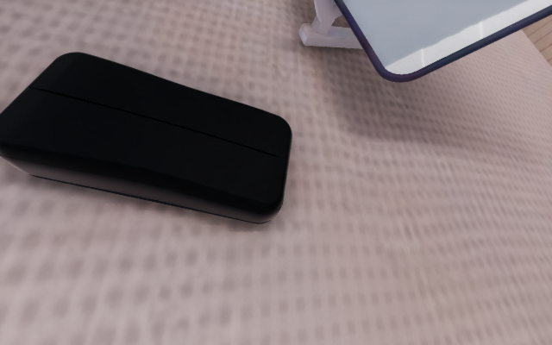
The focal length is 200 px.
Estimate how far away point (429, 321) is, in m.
0.101
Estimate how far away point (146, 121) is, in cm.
7.7
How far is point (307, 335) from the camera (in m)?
0.083
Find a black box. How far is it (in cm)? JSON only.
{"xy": [139, 152], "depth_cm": 7.2}
